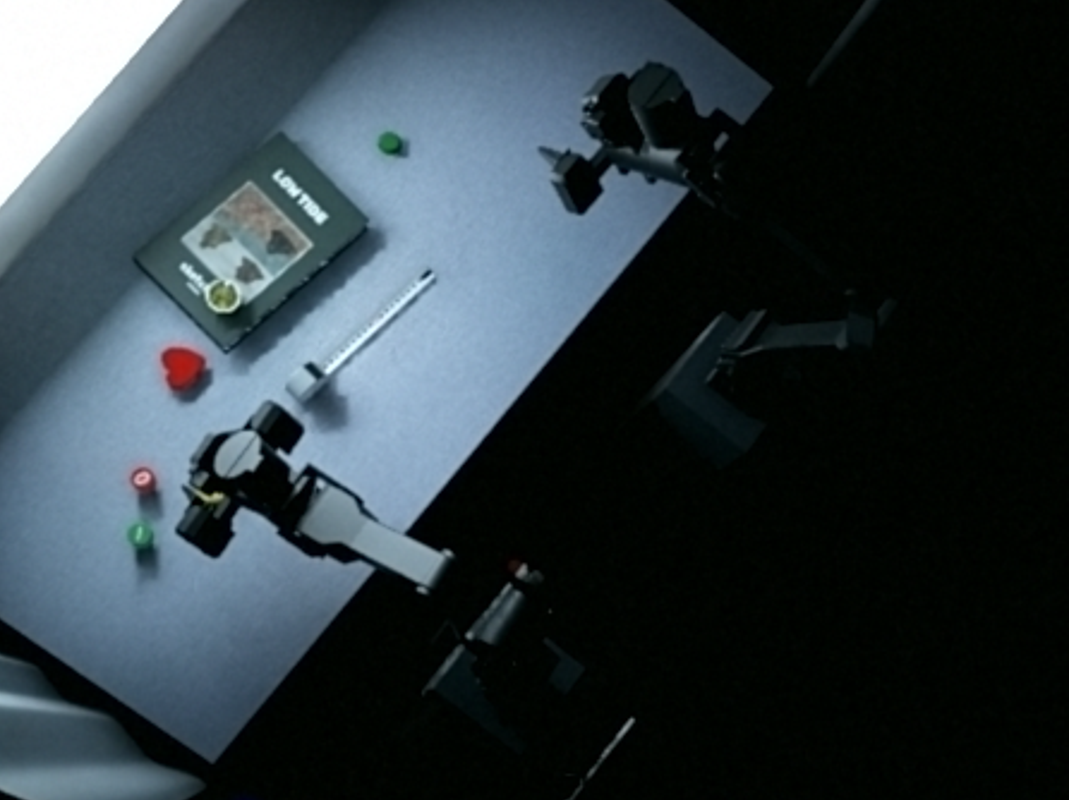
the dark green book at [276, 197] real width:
0.17 m.
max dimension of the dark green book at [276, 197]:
0.25 m.
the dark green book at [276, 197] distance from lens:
1.77 m.
